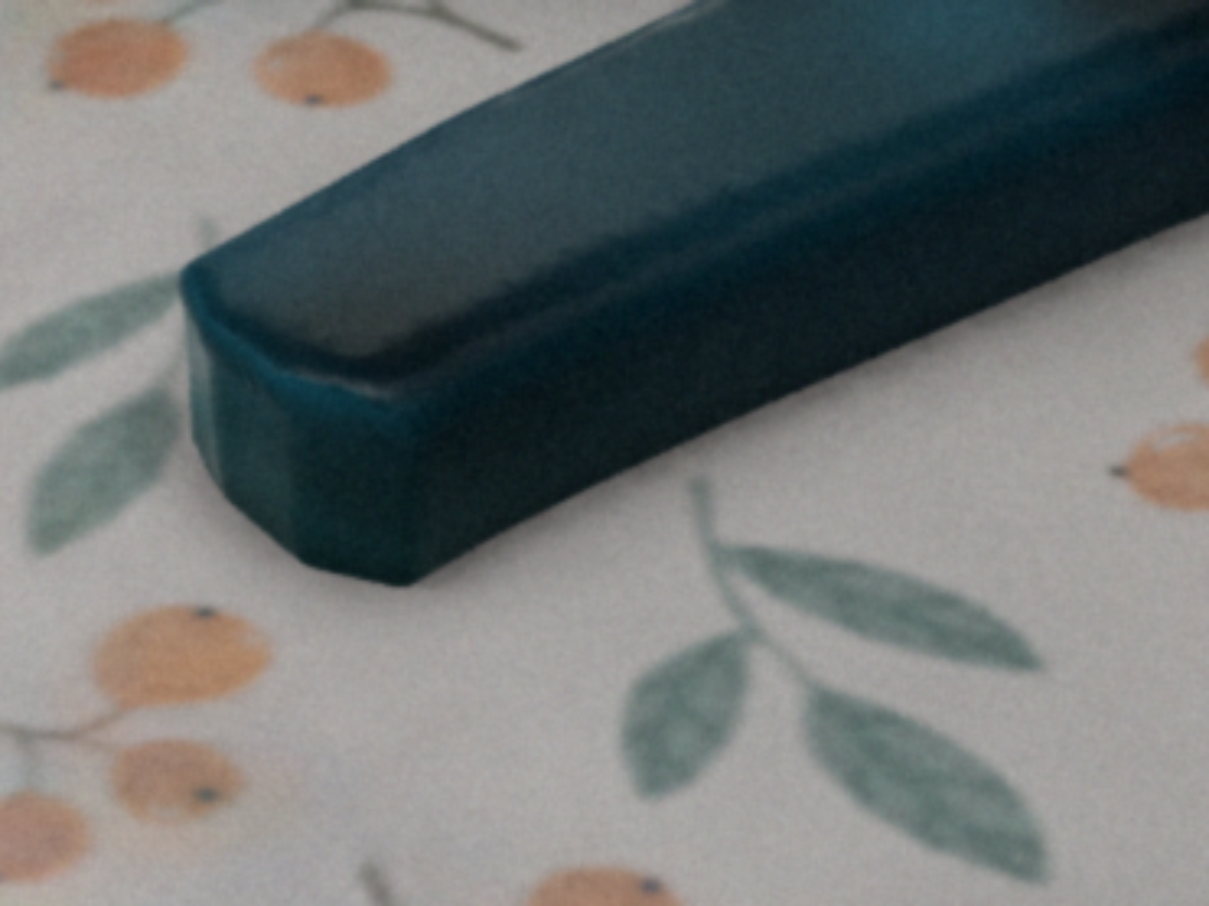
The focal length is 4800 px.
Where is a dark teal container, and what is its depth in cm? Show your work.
Position in the image: (558, 268)
Edge pixels: (674, 13), (839, 374)
Size in pixels = sqrt((839 - 674)^2 + (374 - 13)^2) = 397 px
Real size ≈ 5.9 cm
Depth = focal length * real size / size in pixels = 4800 * 5.9 / 397 = 71.3 cm
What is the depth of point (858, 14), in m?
0.70
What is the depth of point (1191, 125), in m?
0.70
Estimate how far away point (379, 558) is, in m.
0.65
